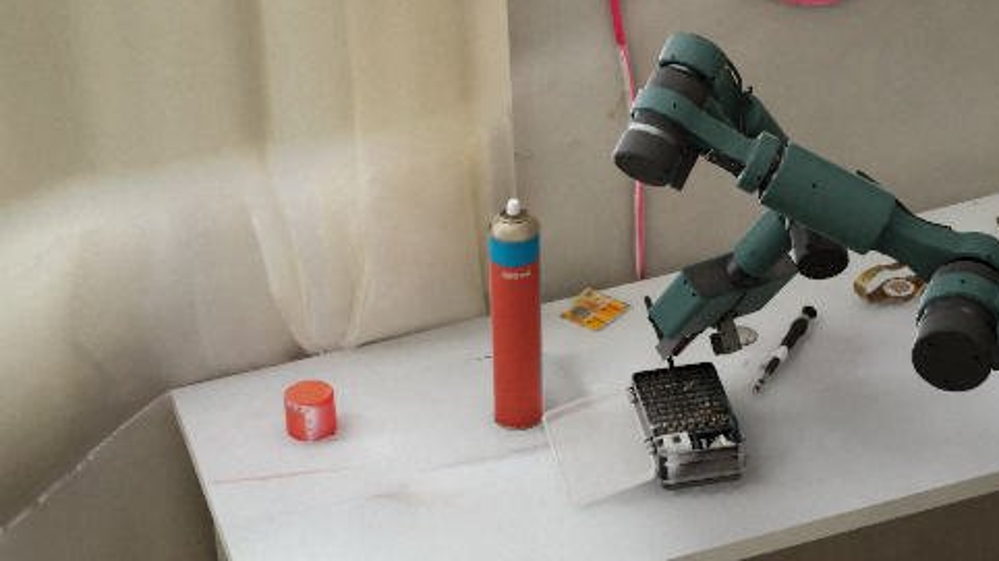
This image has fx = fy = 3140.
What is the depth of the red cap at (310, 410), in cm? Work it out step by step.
Physical span ~ 6.5 cm
Edges: (310, 381), (310, 440)
Apparent span = 440 - 381 = 59 px
Distance from the camera = focal length * physical span / apparent span = 3140 * 6.5 / 59 = 345.9 cm
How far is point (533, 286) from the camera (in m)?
3.31
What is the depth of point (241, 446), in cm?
338.2
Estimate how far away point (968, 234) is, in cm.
294.2
